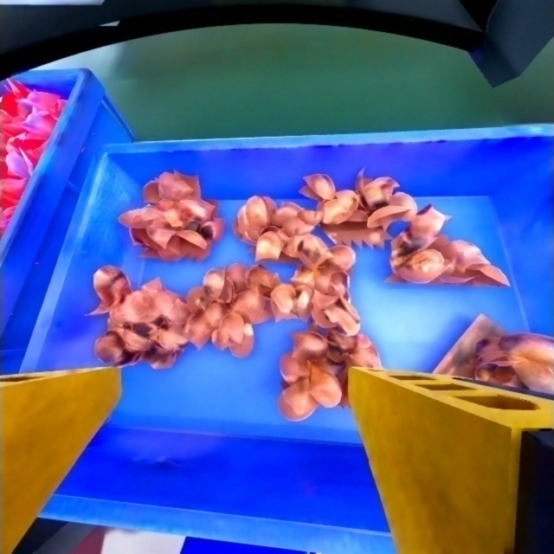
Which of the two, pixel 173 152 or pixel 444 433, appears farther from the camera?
pixel 173 152

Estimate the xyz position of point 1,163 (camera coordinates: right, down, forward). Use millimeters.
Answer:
(-277, -114, 194)

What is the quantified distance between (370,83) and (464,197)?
24.7cm

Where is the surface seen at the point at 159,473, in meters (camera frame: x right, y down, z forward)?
(-0.081, 0.136, 0.133)

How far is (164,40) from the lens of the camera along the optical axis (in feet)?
1.243

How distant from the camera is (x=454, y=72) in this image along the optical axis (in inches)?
11.99

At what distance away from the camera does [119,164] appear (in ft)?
0.643

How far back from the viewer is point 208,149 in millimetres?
177

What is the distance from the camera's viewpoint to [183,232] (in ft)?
0.653

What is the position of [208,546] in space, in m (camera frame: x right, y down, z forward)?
(-0.143, 0.562, 0.402)

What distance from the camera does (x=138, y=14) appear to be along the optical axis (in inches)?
0.39

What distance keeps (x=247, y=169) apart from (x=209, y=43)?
1.273 ft

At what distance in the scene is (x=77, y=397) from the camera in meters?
0.064

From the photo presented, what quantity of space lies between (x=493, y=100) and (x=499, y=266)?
279 mm

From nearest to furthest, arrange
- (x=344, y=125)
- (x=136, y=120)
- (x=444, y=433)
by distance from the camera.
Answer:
(x=444, y=433) → (x=344, y=125) → (x=136, y=120)

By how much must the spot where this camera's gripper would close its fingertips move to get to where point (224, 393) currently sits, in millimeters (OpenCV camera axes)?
(-33, 70, 104)

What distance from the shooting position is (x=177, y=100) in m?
0.333

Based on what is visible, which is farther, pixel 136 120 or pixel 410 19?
pixel 136 120

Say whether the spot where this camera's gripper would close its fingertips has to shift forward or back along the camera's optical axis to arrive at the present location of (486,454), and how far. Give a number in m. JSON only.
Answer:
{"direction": "back", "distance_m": 0.055}

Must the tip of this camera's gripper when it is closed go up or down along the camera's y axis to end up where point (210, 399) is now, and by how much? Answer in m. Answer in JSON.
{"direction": "down", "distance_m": 0.075}

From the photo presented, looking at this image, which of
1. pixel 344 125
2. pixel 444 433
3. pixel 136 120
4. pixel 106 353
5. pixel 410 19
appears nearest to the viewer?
pixel 410 19

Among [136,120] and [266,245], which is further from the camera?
[136,120]

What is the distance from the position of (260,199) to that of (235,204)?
5.9cm

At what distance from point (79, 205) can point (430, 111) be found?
460mm

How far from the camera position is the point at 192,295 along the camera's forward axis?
186mm

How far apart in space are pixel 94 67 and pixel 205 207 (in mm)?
457

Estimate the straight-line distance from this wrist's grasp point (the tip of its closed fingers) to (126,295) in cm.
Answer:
15.2
